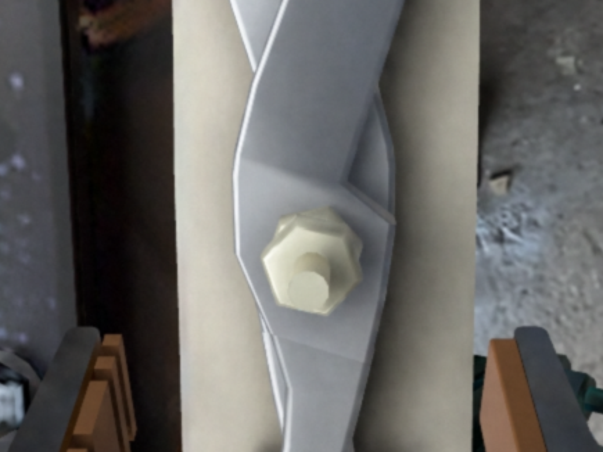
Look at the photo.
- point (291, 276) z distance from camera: 4.3 inches.
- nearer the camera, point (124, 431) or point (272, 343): Point (124, 431).
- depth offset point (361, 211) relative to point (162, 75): -6.3 inches.
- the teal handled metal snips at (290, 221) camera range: 4.7 inches.
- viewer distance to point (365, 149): 5.1 inches.
